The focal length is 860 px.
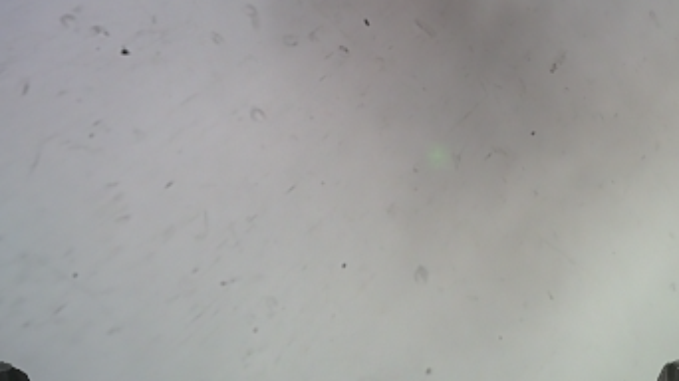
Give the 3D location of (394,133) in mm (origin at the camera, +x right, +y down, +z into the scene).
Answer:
(18, -18, 273)

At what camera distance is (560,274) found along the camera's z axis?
0.29 meters

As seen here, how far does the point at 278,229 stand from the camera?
0.25 metres

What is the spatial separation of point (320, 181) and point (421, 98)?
0.05 metres

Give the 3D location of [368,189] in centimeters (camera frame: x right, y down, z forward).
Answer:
(0.9, 0.0, 26.4)

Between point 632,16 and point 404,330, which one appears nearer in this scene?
point 404,330

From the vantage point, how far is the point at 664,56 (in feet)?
1.14

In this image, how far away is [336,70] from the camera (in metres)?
0.27

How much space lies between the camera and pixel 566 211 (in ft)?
0.99

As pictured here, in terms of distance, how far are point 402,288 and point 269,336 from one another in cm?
4.6

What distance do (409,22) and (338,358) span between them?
114mm

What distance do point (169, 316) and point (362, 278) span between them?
0.191 feet

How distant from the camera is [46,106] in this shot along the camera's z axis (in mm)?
224

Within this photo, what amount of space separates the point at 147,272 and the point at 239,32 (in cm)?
7.6

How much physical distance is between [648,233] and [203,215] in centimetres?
17.6

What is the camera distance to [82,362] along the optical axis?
215mm

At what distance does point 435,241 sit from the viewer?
27.1 centimetres

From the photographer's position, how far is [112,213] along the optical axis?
226 millimetres

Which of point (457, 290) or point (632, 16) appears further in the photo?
point (632, 16)

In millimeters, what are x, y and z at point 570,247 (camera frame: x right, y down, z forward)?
(82, 20, 298)
